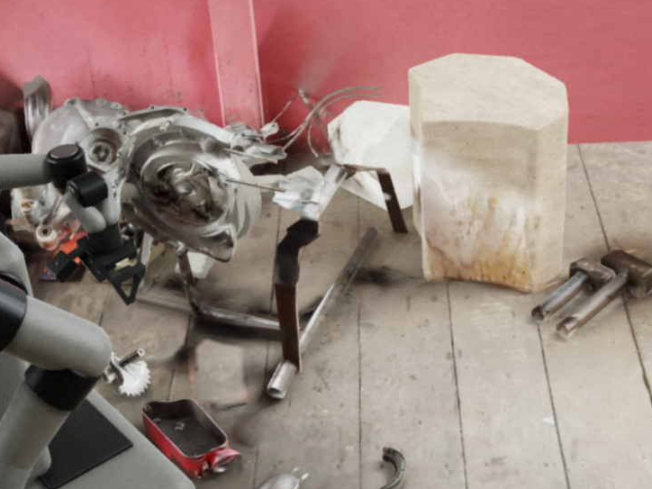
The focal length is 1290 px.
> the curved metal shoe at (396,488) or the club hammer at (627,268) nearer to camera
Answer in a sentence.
The curved metal shoe is closer to the camera.
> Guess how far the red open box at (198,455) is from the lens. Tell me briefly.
About 227 centimeters from the camera.
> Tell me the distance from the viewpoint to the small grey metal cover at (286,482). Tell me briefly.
217 centimeters from the camera.
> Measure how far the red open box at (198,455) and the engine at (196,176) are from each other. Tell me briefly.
About 49 centimeters, straight-line.
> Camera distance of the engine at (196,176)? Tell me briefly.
Close to 230 centimeters.
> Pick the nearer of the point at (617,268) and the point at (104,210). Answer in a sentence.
That would be the point at (104,210).
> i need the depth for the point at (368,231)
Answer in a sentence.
I'd estimate 278 centimeters.
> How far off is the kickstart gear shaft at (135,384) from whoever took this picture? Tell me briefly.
Estimated at 242 centimeters.
